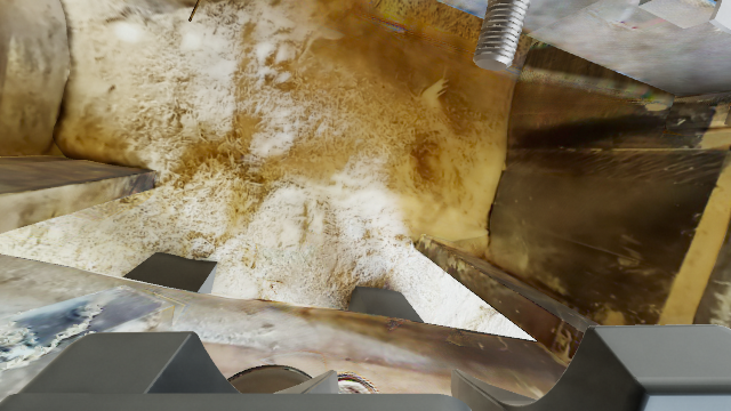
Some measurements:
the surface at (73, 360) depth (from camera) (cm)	4.9
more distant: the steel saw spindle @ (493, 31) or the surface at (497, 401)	steel saw spindle @ (493, 31)
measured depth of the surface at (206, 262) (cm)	83.8
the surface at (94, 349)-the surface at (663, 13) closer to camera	surface at (94, 349)
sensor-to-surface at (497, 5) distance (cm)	20.0
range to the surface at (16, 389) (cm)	17.5
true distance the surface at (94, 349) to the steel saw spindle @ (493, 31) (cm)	22.5
